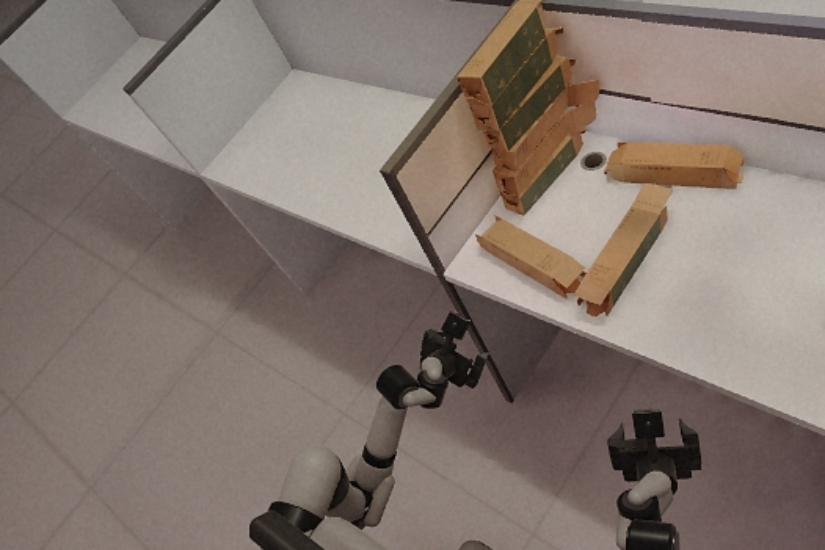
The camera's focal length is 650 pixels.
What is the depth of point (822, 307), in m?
1.164
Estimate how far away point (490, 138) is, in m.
1.366
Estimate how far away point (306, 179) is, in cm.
188.6
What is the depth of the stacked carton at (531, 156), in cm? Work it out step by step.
True span ~ 27.3 cm
Edge pixels: (498, 189), (586, 103)
Apparent span = sqrt((586 - 498)**2 + (189 - 103)**2) = 123 px
Distance from the camera = focal length * true span / apparent span = 650 * 27.3 / 123 = 144.3 cm
